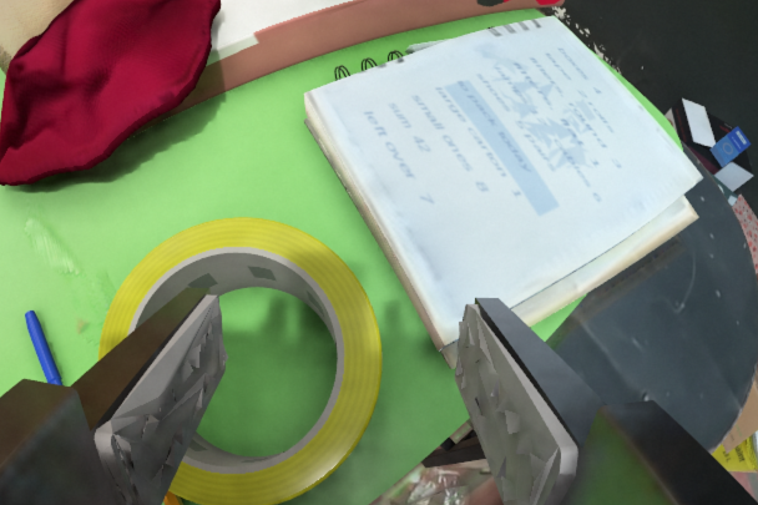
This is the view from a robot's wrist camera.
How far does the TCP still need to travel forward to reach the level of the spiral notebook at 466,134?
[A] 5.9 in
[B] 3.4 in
A
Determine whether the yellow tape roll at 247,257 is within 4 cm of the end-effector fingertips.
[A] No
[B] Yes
A
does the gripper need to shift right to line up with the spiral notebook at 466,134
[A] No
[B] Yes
B
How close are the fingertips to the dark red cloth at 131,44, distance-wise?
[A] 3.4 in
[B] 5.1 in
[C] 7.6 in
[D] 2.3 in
C
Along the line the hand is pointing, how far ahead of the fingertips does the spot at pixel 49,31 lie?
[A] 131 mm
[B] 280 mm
A
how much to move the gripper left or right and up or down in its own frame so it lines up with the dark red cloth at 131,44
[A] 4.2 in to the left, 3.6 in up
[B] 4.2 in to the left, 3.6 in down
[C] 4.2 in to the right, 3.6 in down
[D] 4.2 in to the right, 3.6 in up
A
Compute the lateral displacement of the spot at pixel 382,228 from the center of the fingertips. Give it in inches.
0.6 in to the right
